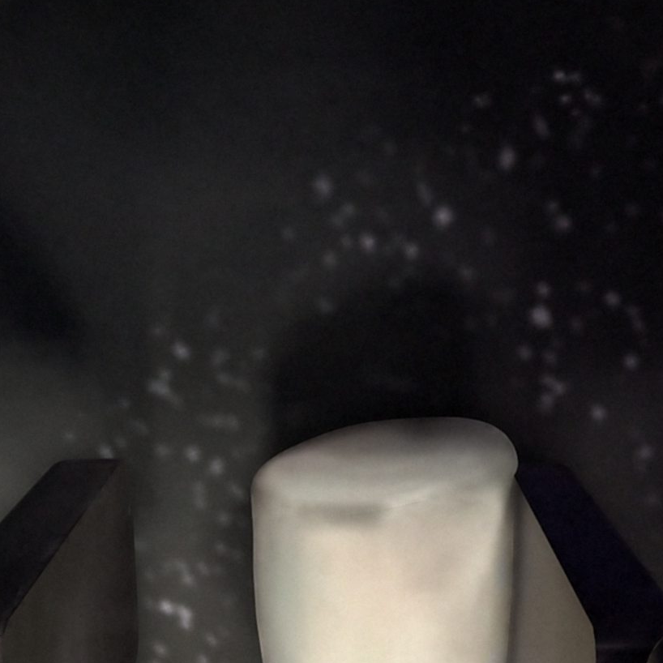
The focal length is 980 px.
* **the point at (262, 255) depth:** 0.11 m
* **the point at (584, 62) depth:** 0.10 m
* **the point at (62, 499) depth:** 0.08 m
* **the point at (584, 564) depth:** 0.07 m
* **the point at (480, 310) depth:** 0.11 m
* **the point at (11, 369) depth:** 0.11 m
